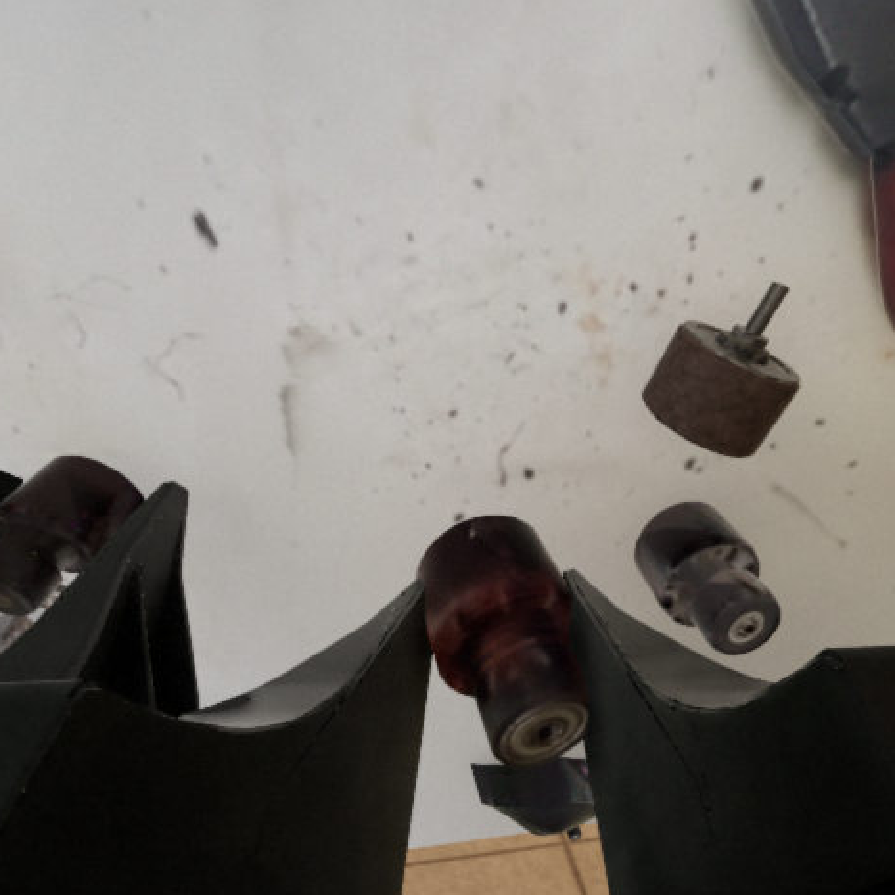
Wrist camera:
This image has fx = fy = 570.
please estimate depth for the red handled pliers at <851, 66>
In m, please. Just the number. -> 0.131
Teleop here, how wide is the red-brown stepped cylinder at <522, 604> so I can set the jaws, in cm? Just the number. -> 3.1
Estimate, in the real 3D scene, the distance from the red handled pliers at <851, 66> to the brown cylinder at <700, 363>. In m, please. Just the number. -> 0.074
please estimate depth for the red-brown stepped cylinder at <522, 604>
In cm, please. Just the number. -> 12.0
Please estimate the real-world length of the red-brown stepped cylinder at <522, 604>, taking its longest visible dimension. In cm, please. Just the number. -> 5.3
